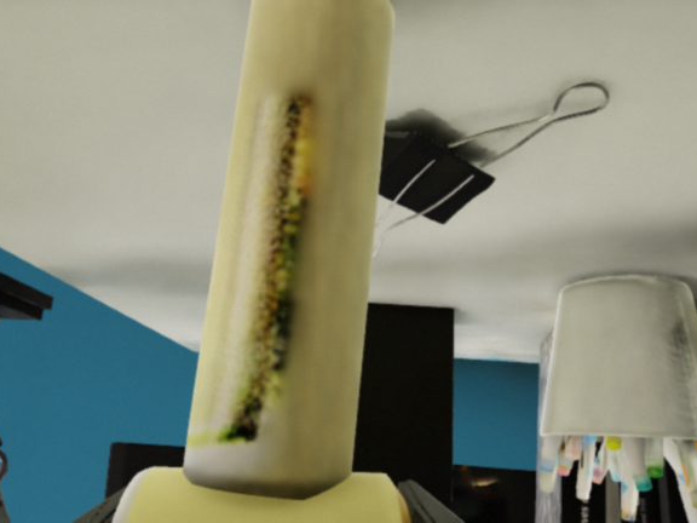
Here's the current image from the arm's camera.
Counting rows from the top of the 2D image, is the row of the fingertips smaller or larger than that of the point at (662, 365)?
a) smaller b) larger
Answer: b
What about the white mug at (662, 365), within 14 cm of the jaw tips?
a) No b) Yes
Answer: a
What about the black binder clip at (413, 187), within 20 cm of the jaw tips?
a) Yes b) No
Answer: a
